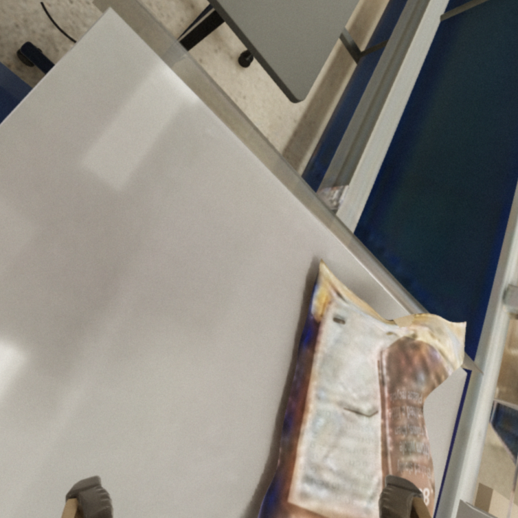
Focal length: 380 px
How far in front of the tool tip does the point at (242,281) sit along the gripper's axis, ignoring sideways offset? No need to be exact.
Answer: Approx. 13 cm
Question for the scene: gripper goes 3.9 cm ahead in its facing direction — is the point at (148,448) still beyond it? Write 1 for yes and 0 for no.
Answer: 1
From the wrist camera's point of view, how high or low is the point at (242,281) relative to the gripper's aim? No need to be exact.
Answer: Up: 8 cm
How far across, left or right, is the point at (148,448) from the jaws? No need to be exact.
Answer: Left: 6 cm
